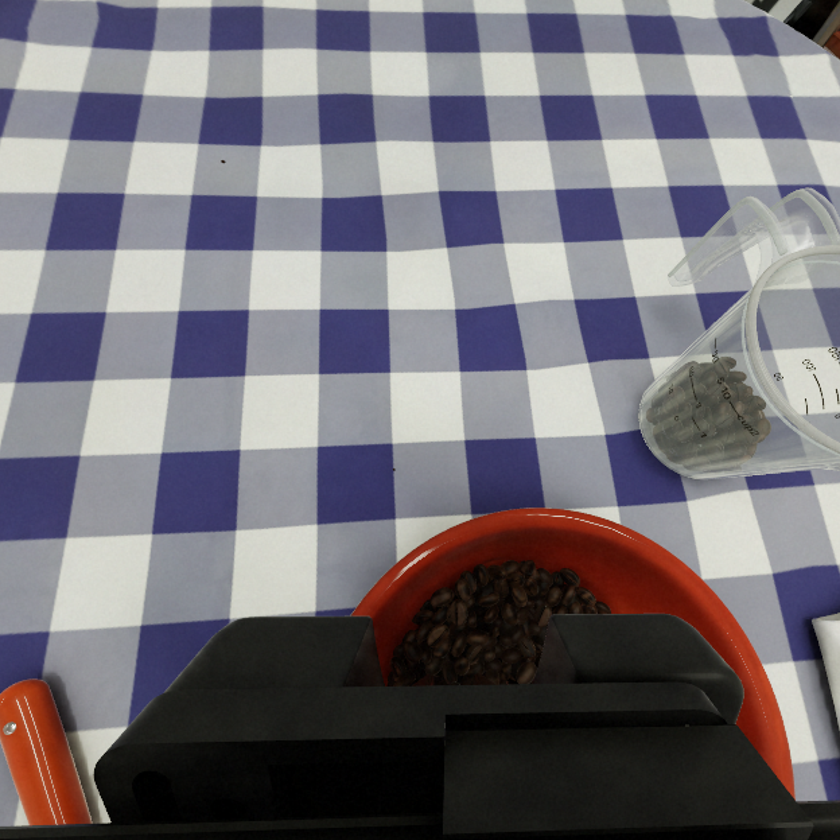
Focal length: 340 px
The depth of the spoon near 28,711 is 6 in.
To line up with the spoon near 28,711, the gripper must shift left.
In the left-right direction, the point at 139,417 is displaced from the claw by 7 in to the left.
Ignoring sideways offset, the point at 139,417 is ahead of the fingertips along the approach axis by 3 in.
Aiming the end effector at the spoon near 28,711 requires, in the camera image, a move down.
